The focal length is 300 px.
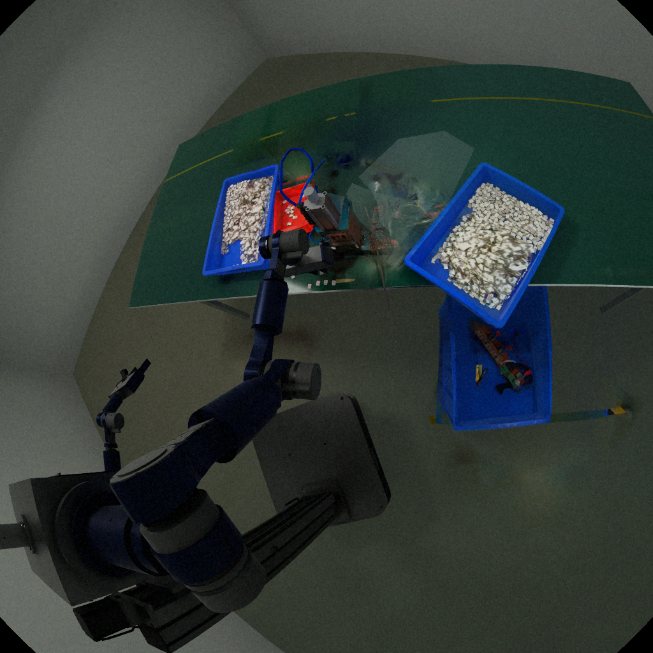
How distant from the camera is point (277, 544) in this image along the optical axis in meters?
0.659

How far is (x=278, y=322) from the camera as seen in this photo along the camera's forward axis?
1.752 ft

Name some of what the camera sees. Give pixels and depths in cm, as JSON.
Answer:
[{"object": "blue bin", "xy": [550, 208], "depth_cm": 65.0}, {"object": "clear plastic bag", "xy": [414, 183], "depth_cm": 78.0}]

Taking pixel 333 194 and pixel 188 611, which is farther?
pixel 333 194

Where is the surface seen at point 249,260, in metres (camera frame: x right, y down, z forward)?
(-0.280, -0.239, 1.047)

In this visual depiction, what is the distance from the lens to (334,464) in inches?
44.89

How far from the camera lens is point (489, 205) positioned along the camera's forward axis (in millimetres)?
758

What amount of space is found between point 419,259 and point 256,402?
0.623 meters

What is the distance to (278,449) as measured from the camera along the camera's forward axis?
1245 millimetres

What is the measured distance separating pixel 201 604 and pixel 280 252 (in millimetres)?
778

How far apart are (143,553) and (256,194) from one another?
3.731 ft

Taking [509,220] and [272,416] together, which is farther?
[509,220]

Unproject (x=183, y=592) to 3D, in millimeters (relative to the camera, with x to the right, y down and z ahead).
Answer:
(-263, 491, 357)

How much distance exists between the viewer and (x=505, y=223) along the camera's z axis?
2.392 feet

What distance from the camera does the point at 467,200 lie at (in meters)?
0.783

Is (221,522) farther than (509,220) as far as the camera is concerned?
No

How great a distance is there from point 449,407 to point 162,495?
105.3 centimetres

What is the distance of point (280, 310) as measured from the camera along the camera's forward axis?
0.542 m
